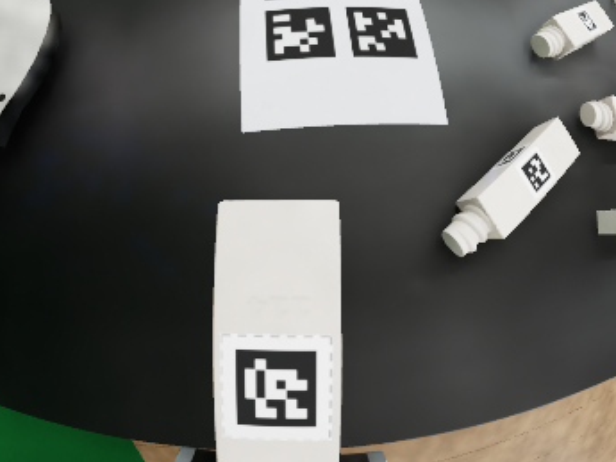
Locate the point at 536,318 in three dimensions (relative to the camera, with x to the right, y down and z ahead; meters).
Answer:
(0.178, 0.065, 0.206)

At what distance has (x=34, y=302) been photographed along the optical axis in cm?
20.6

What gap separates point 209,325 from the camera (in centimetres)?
20.6

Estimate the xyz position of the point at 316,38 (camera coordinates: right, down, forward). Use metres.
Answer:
(0.007, -0.139, 0.209)

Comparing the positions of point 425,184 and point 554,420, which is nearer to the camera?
point 425,184

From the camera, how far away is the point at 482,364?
0.675ft

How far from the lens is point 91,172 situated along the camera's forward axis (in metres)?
0.21

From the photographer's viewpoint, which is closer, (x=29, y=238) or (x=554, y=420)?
(x=29, y=238)

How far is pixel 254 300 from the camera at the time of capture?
0.08 metres

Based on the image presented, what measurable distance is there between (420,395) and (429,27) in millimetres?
275

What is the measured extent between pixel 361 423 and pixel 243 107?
23.5 cm

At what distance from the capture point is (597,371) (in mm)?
205

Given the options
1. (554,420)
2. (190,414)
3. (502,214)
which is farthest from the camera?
(554,420)

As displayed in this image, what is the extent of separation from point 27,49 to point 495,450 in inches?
61.62

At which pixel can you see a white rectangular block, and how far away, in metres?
[265, 411], 0.070 metres

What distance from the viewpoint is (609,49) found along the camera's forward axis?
0.21 m

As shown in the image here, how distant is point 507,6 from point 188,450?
0.37 meters

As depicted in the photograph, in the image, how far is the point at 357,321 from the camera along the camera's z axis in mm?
206
